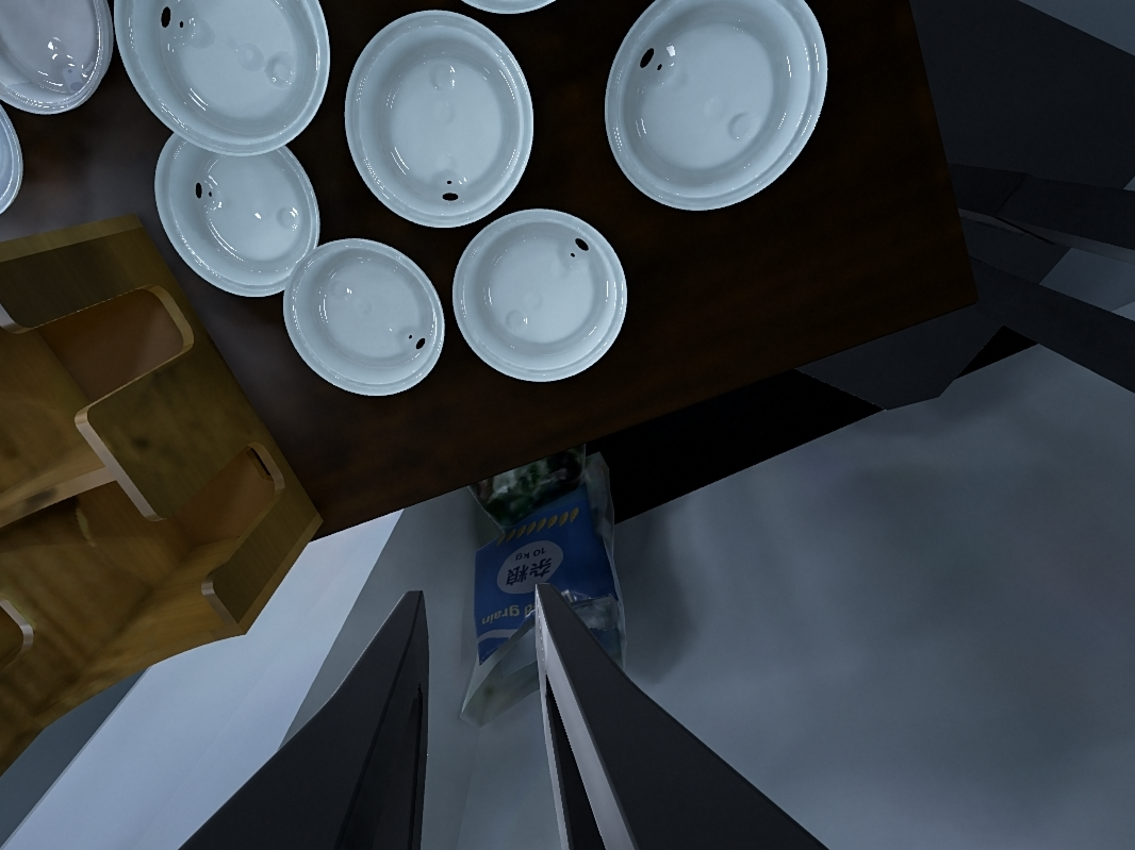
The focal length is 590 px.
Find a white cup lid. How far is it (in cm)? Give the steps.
Location: (740, 68)
Endpoints: (604, 105), (823, 105)
Apparent size = 823 - 604 = 219 px
Actual size: about 9.2 cm
Depth = focal length * actual size / apparent size = 590 * 9.2 / 219 = 24.8 cm
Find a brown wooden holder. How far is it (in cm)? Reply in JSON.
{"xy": [10, 421], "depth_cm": 35.3}
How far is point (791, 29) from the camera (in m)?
0.24
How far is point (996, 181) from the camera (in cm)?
69.6
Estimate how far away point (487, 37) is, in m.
0.26
